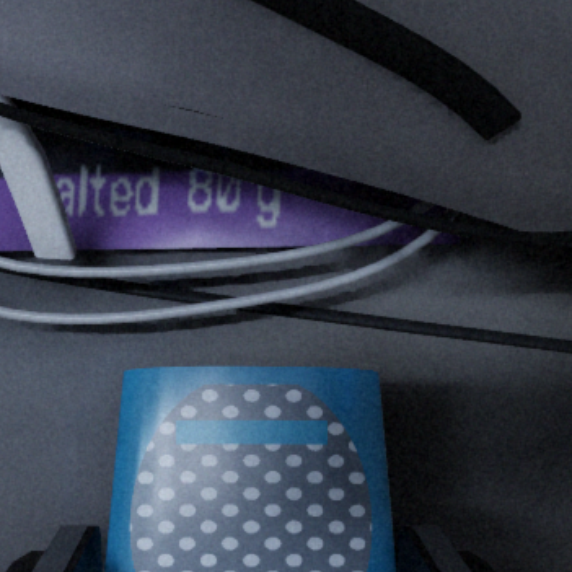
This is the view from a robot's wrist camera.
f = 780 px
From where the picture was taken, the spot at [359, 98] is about 13.6 cm away.
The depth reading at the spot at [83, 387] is 18.0 cm.
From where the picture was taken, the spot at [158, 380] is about 13.5 cm away.
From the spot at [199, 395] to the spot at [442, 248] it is 9.3 cm.
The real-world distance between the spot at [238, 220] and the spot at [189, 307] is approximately 3.1 cm.
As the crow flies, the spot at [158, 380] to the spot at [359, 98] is 5.9 cm.
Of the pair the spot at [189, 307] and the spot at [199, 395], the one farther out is the spot at [189, 307].
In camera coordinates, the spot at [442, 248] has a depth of 20.4 cm.
